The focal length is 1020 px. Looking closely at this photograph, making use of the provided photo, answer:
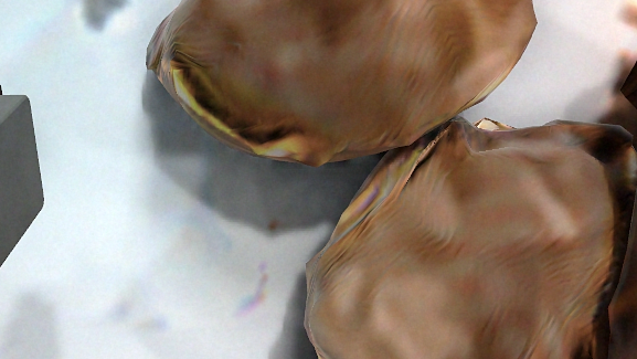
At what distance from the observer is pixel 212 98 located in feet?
0.46

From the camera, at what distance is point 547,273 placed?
14.7 centimetres

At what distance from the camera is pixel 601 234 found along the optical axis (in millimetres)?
153

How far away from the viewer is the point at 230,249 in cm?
18.3

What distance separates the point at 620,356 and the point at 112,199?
89 mm

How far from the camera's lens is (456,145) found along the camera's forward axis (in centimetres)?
14.8

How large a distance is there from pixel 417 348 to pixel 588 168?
0.04 metres

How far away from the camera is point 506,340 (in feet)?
0.48

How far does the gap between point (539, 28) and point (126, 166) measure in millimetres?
73

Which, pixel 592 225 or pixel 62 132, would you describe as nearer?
pixel 592 225

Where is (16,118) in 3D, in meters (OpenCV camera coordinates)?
(-0.027, -0.005, 0.091)

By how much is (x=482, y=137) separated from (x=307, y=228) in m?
0.04

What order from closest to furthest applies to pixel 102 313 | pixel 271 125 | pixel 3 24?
pixel 271 125 → pixel 3 24 → pixel 102 313

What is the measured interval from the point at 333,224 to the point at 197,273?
0.03 meters

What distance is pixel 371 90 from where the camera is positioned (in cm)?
13.3

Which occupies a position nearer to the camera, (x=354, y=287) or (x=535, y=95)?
(x=354, y=287)

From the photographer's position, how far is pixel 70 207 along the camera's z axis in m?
0.18

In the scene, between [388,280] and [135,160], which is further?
[135,160]

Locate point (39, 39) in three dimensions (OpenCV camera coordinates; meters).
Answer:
(-0.045, -0.023, 0.167)

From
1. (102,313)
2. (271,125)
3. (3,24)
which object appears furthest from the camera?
(102,313)

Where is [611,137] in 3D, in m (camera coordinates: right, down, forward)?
(0.048, -0.007, 0.168)

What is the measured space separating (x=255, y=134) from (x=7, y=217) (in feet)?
0.19

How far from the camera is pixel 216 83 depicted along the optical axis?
13.9 centimetres
